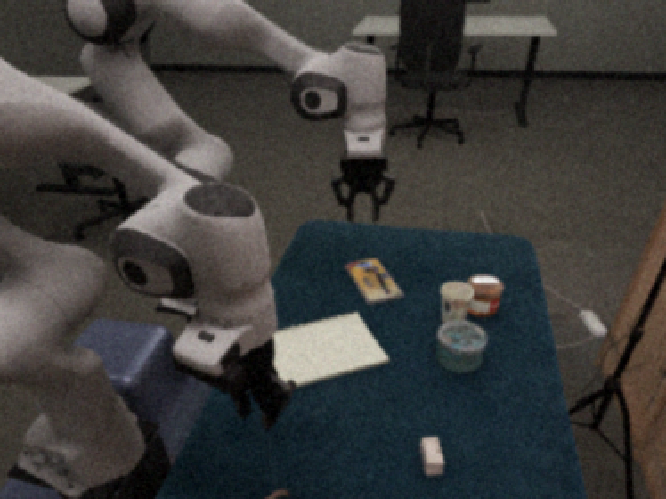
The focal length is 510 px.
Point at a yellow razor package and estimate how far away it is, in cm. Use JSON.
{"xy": [371, 273], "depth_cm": 136.8}
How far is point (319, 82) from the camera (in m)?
0.904
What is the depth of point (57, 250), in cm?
72.9
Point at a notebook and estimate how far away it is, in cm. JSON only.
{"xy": [316, 359], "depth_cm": 110.4}
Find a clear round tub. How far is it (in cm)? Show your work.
Position in the image: (449, 359)
Opposite edges: (436, 357), (480, 362)
Apparent span = sqrt((480 - 436)**2 + (362 - 357)**2) = 44 px
True span ~ 9.0 cm
Distance from the camera = focal length * true span / apparent span = 510 * 9.0 / 44 = 104.3 cm
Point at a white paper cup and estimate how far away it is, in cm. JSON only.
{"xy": [456, 296], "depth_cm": 120.5}
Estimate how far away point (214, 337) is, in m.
0.564
